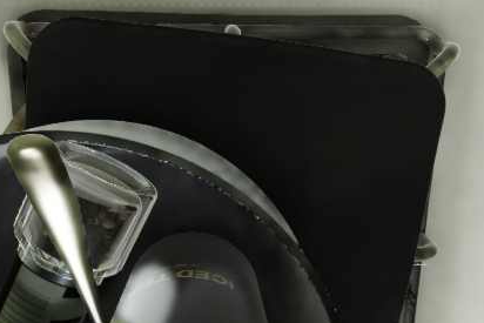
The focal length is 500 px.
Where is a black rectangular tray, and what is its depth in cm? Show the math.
Location: (392, 18)
Edge pixels: (21, 16), (414, 19)
Apparent span = √((414 - 21)² + (19 - 16)²) = 393 px
Real span ≈ 19.3 cm
Distance from the camera = focal length · real span / apparent span = 500 · 19.3 / 393 = 24.6 cm
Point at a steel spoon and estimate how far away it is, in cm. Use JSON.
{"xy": [38, 156], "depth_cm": 12.6}
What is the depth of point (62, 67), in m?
0.204
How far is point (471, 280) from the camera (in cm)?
28.4
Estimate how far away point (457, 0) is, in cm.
24.7
